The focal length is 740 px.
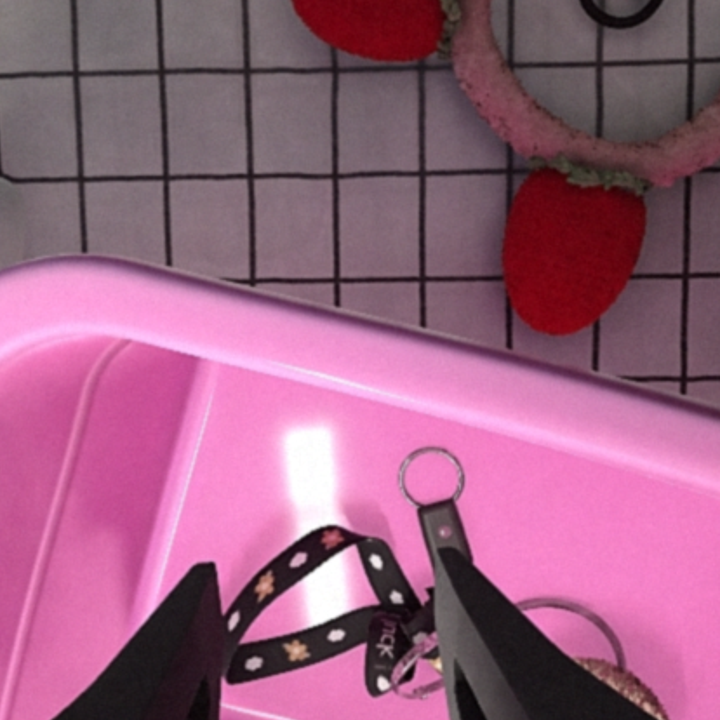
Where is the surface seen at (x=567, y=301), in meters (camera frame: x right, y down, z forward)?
(0.084, -0.024, 0.300)

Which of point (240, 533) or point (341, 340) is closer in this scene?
point (341, 340)

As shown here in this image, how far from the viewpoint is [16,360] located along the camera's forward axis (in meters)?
0.158

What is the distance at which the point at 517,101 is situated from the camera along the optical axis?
0.939 feet

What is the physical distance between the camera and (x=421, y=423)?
342mm

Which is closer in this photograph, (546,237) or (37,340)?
(37,340)

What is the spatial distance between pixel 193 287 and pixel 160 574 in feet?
0.816

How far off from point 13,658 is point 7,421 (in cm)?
9.6

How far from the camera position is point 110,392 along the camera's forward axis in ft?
0.761

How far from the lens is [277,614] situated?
36.2 cm

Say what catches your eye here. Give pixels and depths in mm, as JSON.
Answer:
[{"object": "black printed lanyard", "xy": [388, 583], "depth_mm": 355}, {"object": "pink headband", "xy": [569, 249], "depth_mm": 293}]

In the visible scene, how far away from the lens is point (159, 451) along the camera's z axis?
31.2 cm

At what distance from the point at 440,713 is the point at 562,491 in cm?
12.3

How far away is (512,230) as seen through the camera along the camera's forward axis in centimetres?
30.4

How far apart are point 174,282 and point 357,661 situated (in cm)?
27.2

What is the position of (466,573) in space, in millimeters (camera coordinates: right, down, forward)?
(14, 28, 100)

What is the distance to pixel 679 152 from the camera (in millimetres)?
294

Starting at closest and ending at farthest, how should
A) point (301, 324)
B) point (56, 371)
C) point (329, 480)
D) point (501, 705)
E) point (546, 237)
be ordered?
point (501, 705), point (301, 324), point (56, 371), point (546, 237), point (329, 480)
